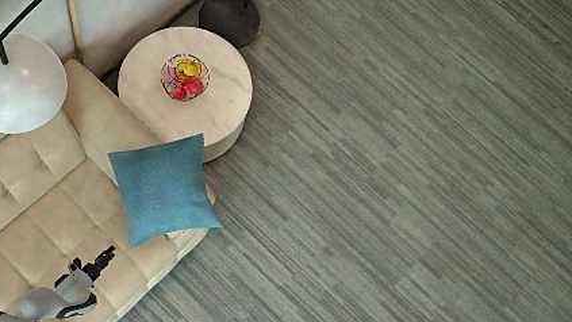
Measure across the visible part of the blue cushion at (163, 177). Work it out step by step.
Real size ≈ 38.9 cm
Edges: (155, 144), (176, 231)
Size in pixels = √((176 − 155)² + (231 − 144)²) = 89 px
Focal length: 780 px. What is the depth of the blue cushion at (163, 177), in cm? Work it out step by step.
Depth = focal length × real size ÷ size in pixels = 780 × 38.9 ÷ 89 = 340.9 cm
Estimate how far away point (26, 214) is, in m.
3.557
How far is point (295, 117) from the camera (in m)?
4.248
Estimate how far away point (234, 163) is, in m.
4.133
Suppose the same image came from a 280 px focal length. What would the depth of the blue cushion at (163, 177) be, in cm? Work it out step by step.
Depth = focal length × real size ÷ size in pixels = 280 × 38.9 ÷ 89 = 122.4 cm
